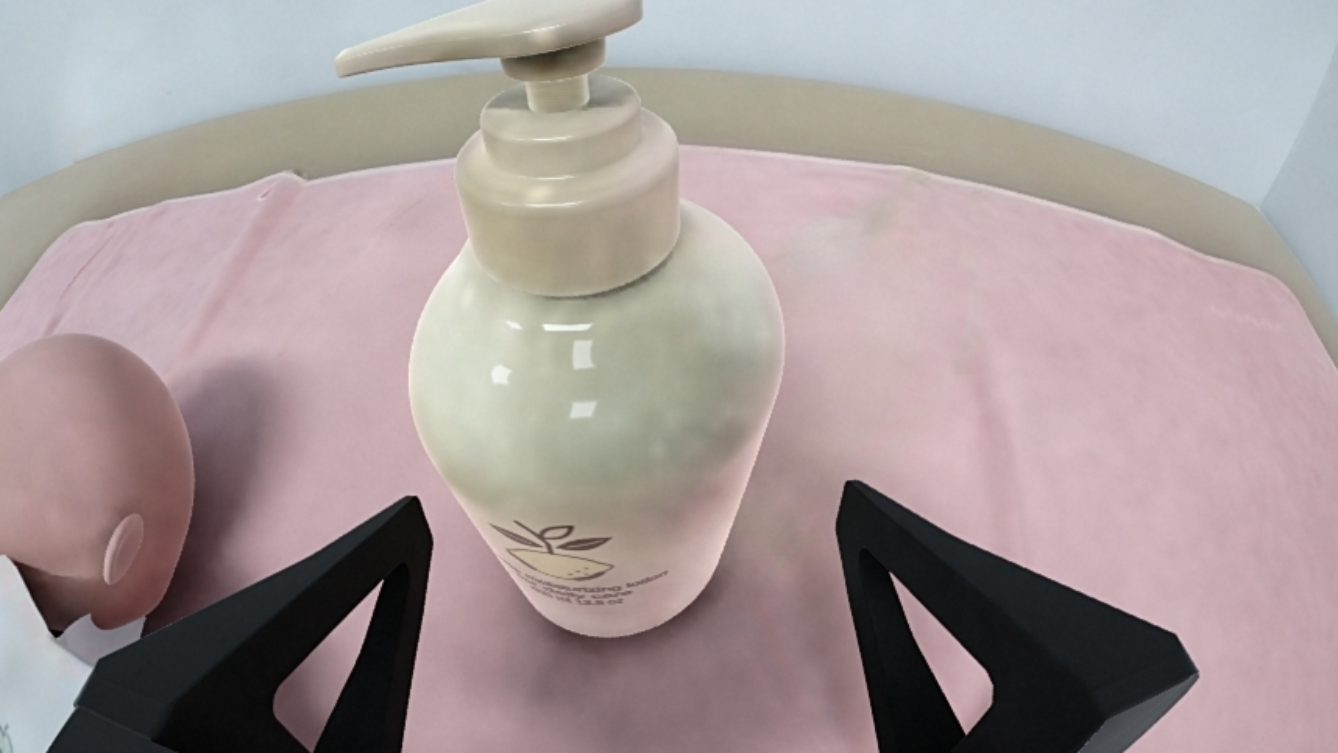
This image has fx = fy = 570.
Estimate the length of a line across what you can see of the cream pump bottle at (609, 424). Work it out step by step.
Actual span ≈ 6.1 cm
Endpoints: (430, 459), (777, 393)
Apparent span = √((777 − 430)² + (459 − 393)²) = 353 px
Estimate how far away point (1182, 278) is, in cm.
26.9
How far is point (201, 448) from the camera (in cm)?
22.6
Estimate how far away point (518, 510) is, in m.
0.091
